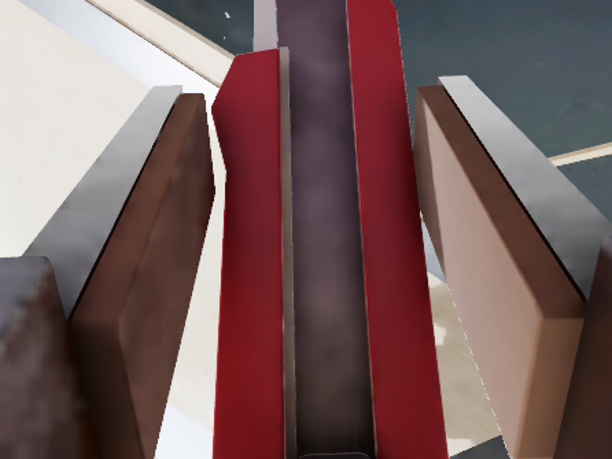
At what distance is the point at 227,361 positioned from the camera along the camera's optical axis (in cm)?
7.6

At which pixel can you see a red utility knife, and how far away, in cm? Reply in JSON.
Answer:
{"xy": [349, 354], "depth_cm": 8.0}

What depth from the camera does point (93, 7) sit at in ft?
0.88

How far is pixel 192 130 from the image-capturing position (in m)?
0.07

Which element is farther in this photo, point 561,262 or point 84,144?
point 84,144

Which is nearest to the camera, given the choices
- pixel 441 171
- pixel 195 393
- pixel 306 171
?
pixel 441 171

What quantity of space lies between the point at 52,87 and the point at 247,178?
286 mm

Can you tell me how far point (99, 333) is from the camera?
0.135ft

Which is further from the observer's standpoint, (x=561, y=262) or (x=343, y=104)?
(x=343, y=104)

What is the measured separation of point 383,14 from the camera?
0.09m

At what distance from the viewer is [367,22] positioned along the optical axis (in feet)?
0.30

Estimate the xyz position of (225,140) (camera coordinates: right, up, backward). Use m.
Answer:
(-0.011, 0.012, -0.087)

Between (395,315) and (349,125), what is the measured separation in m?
0.03

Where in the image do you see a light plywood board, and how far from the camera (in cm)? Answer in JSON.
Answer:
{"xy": [48, 121], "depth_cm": 35.9}

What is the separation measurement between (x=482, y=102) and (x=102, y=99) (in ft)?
0.92

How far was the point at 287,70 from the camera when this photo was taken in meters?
0.09

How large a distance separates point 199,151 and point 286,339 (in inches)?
1.01

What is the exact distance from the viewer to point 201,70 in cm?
26.6

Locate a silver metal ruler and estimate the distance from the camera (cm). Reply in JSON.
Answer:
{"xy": [62, 8], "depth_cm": 27.9}

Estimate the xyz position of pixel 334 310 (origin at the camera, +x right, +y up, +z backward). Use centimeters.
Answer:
(0.4, -1.0, -8.2)
